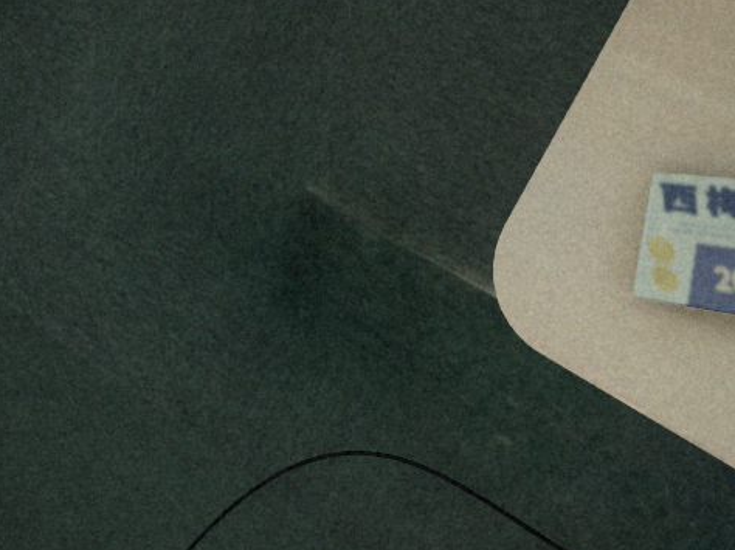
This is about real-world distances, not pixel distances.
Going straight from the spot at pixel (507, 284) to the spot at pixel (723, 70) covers 6.0 inches.
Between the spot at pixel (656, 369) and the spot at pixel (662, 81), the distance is 5.8 inches.
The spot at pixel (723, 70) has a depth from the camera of 18.7 inches.
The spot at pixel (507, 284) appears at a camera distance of 19.9 inches.
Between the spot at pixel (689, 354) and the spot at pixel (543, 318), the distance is 2.9 inches.
